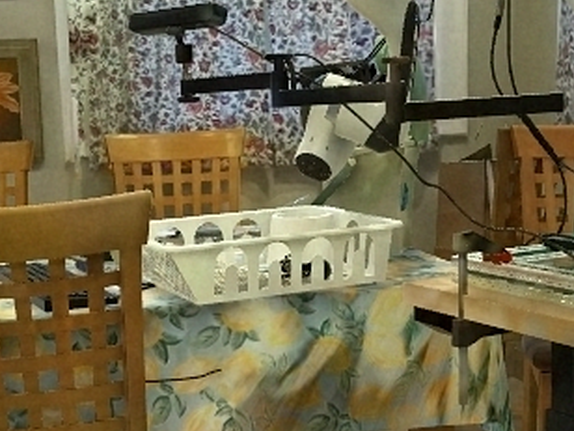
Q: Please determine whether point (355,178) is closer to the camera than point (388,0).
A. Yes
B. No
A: B
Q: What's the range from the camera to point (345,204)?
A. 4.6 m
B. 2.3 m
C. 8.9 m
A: B
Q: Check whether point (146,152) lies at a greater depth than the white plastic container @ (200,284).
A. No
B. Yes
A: B
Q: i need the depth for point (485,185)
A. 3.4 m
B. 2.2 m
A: A
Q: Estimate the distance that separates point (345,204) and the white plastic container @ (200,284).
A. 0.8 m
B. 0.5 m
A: B
